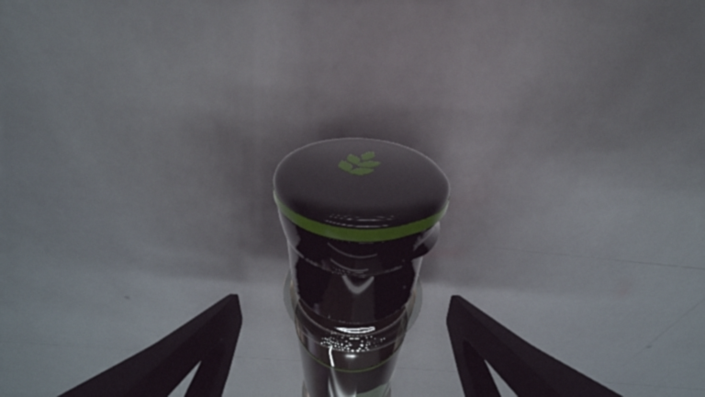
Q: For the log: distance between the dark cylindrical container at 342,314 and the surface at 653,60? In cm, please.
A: About 10.3 centimetres.
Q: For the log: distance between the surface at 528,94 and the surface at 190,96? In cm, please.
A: About 9.5 centimetres.
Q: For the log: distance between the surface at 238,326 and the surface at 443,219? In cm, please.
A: About 8.5 centimetres.
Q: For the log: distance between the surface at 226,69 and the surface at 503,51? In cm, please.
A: About 7.3 centimetres.
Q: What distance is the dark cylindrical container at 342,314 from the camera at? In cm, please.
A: I'd estimate 6.5 centimetres.
